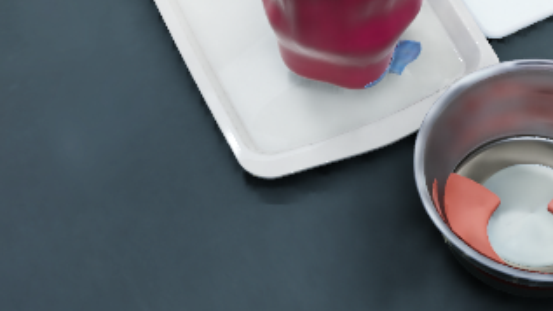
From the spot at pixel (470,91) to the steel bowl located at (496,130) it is 3.0cm.
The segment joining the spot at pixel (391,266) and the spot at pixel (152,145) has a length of 14.3cm.
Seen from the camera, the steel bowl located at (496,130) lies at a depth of 61.3cm.
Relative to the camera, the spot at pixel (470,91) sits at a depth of 59.5cm.
